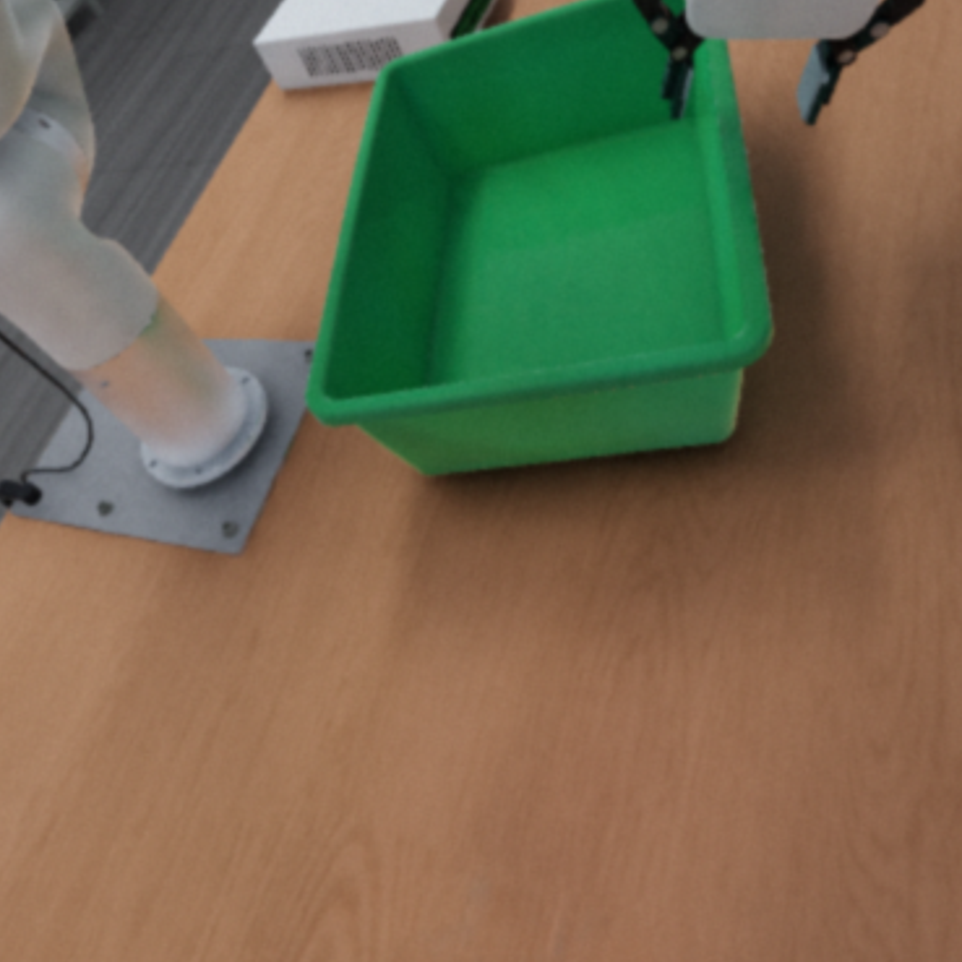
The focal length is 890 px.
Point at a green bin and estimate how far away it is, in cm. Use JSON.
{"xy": [530, 152], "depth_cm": 86.0}
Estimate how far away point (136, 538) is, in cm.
77.8
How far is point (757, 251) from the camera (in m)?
0.53
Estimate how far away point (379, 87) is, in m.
0.81
